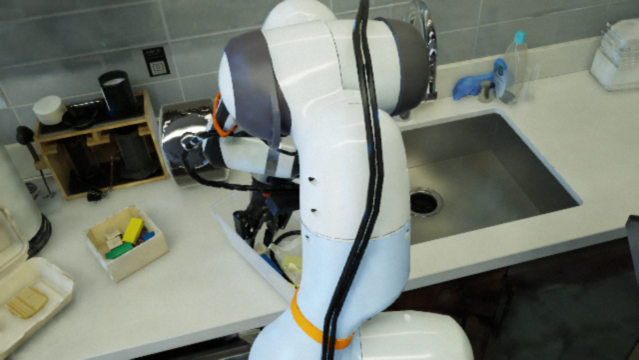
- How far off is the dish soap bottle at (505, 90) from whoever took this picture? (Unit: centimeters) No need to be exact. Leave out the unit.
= 153
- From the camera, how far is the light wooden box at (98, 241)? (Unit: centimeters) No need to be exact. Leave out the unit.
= 122
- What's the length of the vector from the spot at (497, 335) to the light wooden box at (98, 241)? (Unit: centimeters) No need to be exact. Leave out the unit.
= 97
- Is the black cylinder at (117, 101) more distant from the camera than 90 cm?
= yes
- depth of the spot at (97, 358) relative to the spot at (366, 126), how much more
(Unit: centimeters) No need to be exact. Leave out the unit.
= 60
